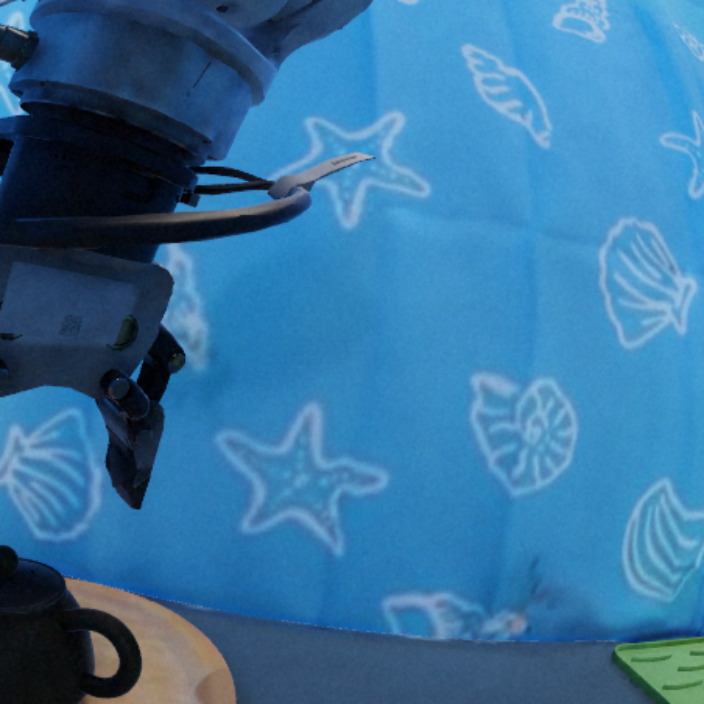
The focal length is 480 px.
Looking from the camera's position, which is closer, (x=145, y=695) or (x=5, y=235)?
(x=5, y=235)

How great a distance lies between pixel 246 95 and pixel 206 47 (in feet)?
0.080

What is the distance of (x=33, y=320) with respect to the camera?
0.372ft

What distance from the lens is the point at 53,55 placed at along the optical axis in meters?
0.090

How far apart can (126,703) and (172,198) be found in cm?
20.6

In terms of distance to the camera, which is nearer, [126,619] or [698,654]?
[126,619]

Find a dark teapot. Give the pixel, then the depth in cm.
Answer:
[31, 690], 10.9 cm

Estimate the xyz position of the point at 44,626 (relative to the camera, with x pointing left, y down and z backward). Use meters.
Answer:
(0.109, 0.097, -0.125)

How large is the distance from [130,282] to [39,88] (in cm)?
6.8

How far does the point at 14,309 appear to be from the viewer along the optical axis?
10.7 cm

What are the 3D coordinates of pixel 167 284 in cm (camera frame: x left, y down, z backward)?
(6.0, -2.4, -15.0)

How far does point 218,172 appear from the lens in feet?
0.520

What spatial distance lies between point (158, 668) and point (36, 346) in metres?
0.176

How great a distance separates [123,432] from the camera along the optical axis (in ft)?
0.550

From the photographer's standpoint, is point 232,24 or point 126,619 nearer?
point 232,24

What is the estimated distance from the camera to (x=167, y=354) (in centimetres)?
17.0

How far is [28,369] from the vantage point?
117 millimetres

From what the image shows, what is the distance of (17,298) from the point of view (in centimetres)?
10.7
